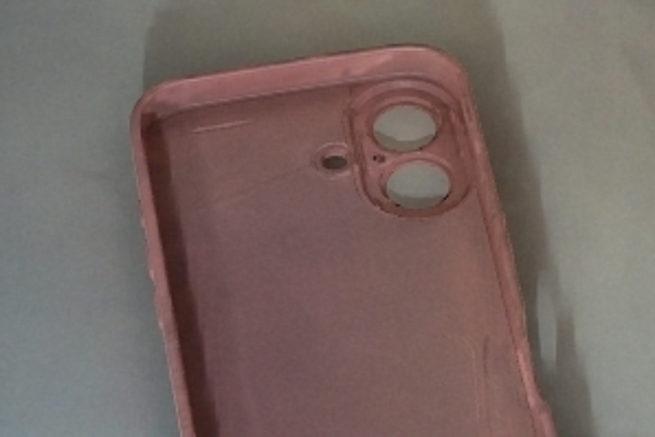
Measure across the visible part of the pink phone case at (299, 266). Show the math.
True span ≈ 7.6 cm
Edges: (154, 291), (508, 232)
Apparent span = sqrt((508 - 154)^2 + (291 - 232)^2) = 359 px
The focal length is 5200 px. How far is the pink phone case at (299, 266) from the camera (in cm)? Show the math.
Depth = focal length * true span / apparent span = 5200 * 7.6 / 359 = 110.1 cm
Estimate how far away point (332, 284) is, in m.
1.10
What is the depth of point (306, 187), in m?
1.12
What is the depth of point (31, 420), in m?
1.08
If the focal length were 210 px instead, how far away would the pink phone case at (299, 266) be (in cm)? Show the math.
Depth = focal length * true span / apparent span = 210 * 7.6 / 359 = 4.4 cm
